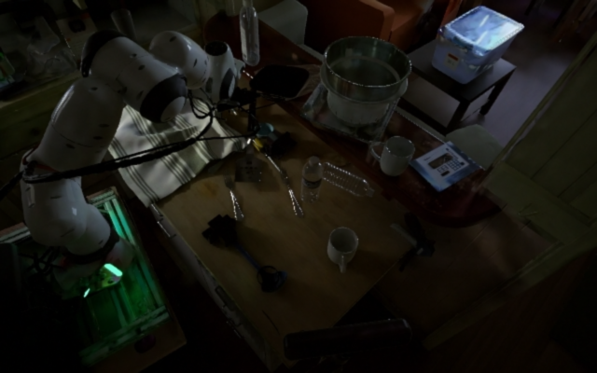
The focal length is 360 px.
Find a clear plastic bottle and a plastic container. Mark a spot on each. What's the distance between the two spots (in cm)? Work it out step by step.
Clear plastic bottle: pixel (359, 190), depth ≈ 117.5 cm
Plastic container: pixel (480, 48), depth ≈ 219.0 cm
Gap across the image ≈ 125.7 cm
Depth gap = 219.0 - 117.5 = 101.5 cm
Straight-line distance = √(gap across the image² + depth gap²) = √(125.7² + 101.5²) = 161.6 cm
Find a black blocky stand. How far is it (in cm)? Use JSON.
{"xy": [215, 231], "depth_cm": 106.3}
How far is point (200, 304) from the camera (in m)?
1.89
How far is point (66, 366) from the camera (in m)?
0.88
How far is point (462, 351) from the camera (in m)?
1.82
